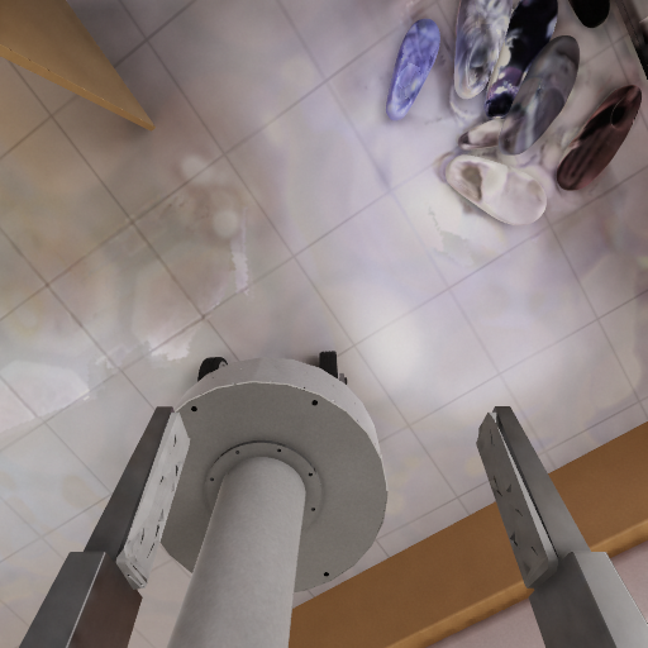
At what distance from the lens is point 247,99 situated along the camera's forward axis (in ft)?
3.18

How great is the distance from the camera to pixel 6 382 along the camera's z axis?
1.16 m

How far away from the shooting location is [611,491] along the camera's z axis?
42.04 inches

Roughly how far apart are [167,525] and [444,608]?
0.76 metres

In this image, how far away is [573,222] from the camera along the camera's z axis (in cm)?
104.2

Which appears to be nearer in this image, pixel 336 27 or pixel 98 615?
pixel 98 615

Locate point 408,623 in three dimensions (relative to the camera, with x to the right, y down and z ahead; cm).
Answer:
(23.0, 81.7, 108.9)

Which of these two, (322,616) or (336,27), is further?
(322,616)

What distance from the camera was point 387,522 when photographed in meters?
1.28

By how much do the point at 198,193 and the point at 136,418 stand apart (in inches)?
26.84

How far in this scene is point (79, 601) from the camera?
0.232 feet

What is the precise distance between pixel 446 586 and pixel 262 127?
1.32 meters

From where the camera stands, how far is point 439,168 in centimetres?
100.9

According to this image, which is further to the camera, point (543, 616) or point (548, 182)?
point (548, 182)

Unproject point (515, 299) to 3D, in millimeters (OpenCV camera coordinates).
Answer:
(526, -68, 1095)

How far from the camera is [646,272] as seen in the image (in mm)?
1075

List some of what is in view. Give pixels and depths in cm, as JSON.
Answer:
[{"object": "grey slipper", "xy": [547, 71], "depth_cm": 87.6}, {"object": "blue-purple shoe", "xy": [410, 61], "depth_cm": 88.9}, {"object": "mottled grey shoe", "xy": [482, 56], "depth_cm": 88.3}, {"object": "dark reddish-brown shoe", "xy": [600, 137], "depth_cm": 92.9}, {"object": "white shoe", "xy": [500, 191], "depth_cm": 96.2}]

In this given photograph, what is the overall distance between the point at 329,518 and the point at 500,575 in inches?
21.12
